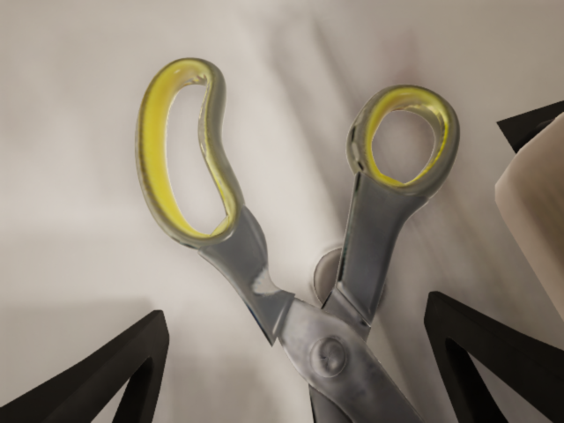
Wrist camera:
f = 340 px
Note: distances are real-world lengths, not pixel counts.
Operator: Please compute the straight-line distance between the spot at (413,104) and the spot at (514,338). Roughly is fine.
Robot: Roughly 10cm
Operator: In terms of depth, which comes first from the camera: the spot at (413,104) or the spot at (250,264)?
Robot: The spot at (250,264)
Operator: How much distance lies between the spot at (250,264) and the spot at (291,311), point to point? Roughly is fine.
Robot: Roughly 2cm
